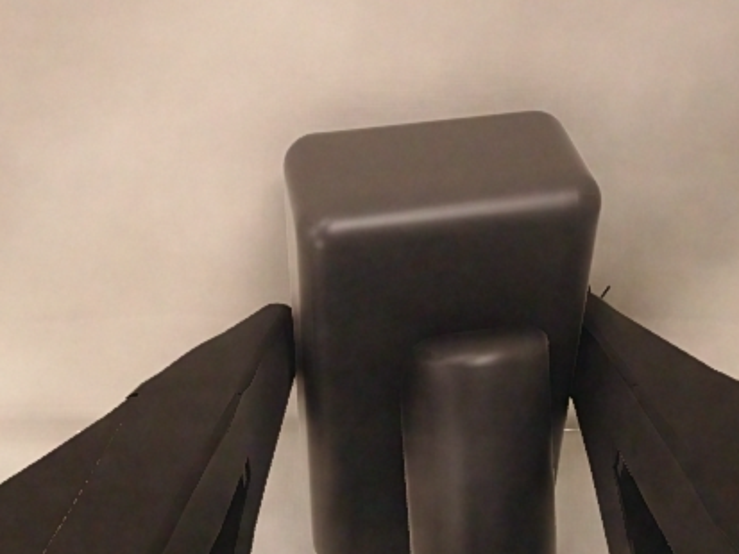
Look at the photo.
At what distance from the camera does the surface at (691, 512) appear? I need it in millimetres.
97
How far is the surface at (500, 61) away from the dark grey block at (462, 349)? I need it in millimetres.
40
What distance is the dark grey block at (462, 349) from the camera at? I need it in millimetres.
120
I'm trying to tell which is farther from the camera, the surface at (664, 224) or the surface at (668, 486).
surface at (664, 224)
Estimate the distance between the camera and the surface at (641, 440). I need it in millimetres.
112
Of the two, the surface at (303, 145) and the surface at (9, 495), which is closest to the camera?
surface at (9, 495)
